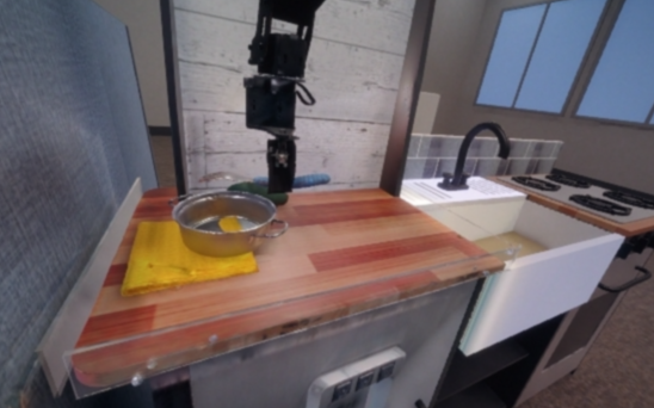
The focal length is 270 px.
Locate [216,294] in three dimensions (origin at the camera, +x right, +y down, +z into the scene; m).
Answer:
(-0.089, 0.072, 0.221)

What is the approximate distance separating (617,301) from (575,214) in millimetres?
367

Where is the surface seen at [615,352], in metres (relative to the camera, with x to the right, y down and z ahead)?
(0.936, 0.481, 0.887)

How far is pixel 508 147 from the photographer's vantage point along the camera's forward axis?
448 mm

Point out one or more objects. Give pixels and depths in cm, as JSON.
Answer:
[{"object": "oven", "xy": [569, 346], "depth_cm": 66.5}, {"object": "silver metal pot", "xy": [199, 221], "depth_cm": 30.0}, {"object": "yellow cloth", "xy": [147, 267], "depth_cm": 22.7}]

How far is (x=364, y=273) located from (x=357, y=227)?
9.4 centimetres

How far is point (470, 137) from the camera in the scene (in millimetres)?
506

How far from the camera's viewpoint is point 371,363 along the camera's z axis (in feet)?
0.967

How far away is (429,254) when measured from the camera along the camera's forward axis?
31.1cm

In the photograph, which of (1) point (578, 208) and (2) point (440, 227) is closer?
(2) point (440, 227)

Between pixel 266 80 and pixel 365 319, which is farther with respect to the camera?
pixel 365 319

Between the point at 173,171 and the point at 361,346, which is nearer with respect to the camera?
the point at 361,346

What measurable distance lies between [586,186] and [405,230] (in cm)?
62.7

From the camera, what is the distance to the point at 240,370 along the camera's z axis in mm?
228

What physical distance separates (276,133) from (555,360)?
85.7 centimetres

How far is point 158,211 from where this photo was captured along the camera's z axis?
1.085 ft

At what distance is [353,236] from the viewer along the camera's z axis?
32.9cm

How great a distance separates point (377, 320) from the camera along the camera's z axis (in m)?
0.280
